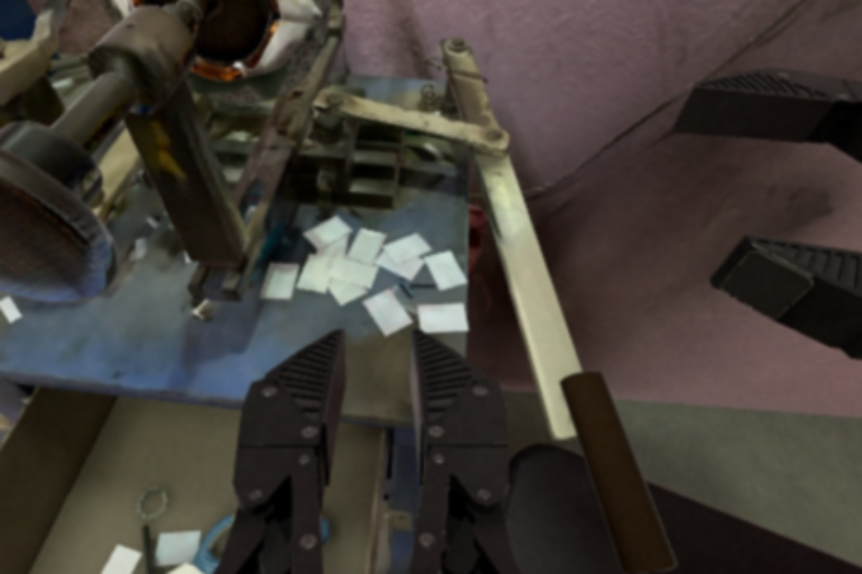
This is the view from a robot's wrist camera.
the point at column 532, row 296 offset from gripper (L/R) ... 3 inches right
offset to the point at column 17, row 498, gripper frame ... 9 inches left, then 5 inches down, then 2 inches forward
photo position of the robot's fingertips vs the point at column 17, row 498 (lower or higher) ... higher
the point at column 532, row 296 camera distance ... 10 inches
